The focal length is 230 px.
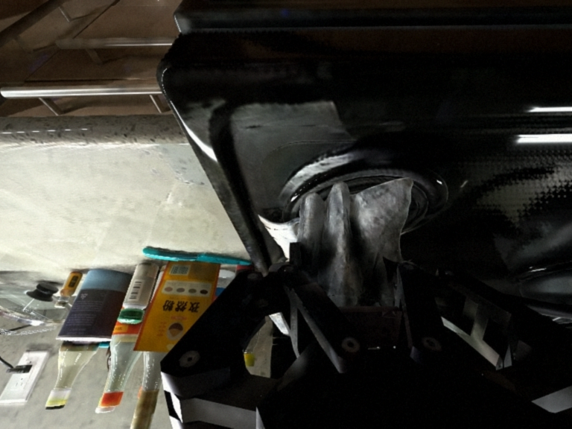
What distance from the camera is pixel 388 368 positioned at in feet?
0.213

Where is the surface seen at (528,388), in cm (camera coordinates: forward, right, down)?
(6.2, 7.4, 5.3)

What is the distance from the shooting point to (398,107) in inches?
5.08

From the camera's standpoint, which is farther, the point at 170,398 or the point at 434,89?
the point at 434,89

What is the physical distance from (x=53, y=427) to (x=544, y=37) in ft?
3.471

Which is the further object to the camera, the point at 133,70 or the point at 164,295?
the point at 164,295

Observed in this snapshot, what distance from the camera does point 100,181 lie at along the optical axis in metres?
0.285

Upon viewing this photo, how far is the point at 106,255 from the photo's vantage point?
48.1cm

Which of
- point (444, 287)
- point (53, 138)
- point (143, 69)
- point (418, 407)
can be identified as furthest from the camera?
point (143, 69)

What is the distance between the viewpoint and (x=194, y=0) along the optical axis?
15.3cm

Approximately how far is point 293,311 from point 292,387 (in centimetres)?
3.6

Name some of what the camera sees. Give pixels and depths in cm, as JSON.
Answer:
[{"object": "green capped container", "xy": [132, 304], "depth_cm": 46.6}, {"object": "clear round lid", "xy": [8, 295], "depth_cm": 57.9}]

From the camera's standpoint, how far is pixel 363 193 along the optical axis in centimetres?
14.4

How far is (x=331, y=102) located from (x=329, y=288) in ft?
0.370

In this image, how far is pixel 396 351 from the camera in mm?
70

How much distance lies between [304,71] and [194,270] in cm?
47.1

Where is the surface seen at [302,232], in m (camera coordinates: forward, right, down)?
(0.162, 0.014, 0.014)

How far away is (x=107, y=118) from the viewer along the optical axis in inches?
9.24
